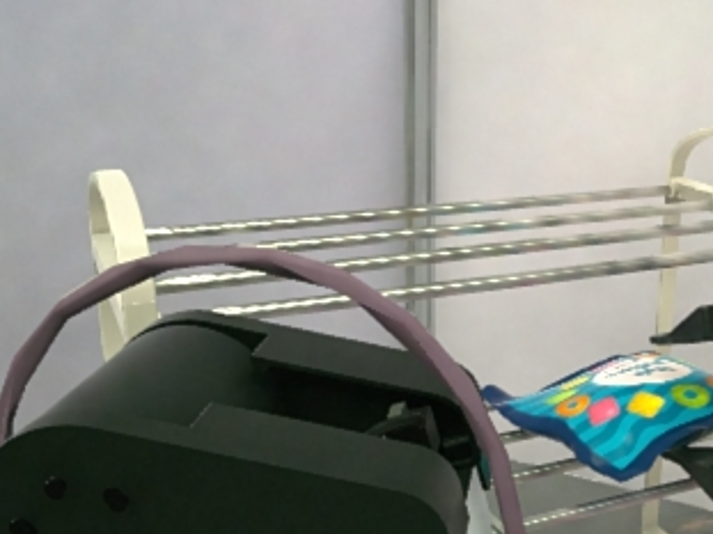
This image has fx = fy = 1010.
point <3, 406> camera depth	12.7 inches
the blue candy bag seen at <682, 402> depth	25.7 inches
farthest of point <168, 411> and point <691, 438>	point <691, 438>
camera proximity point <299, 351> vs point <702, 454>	point <299, 351>
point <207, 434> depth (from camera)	10.3 inches
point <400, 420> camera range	11.4 inches
